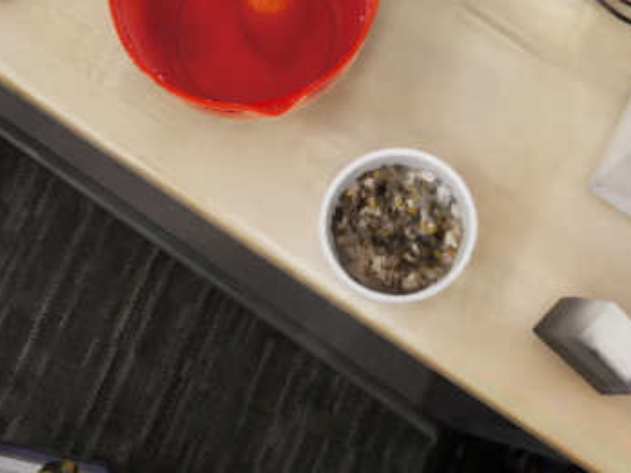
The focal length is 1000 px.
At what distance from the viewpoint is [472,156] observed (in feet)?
1.89

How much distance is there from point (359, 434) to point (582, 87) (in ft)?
3.35

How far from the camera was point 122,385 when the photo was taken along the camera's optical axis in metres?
1.53

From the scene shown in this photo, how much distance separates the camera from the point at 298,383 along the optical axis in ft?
5.03

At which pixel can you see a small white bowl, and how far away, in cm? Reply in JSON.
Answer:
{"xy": [436, 165], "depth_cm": 51.8}

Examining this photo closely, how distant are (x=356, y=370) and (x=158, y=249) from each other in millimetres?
359

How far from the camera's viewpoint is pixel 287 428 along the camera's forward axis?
152.2 cm

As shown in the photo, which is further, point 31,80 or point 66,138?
point 66,138

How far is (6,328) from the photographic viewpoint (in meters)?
1.54

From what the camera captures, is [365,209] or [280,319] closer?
[365,209]

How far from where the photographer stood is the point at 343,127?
578 mm

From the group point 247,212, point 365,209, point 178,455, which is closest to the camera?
point 365,209

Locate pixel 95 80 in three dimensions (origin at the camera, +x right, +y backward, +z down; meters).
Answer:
(-0.127, -0.582, -0.090)

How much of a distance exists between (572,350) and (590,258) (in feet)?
0.23

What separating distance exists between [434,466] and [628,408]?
88.8 cm

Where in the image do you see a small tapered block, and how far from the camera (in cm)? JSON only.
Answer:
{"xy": [615, 352], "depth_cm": 48.9}

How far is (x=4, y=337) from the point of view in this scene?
5.043 feet

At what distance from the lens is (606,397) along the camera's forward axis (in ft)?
1.82

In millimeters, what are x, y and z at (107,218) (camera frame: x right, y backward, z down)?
(-323, -1566, -28)
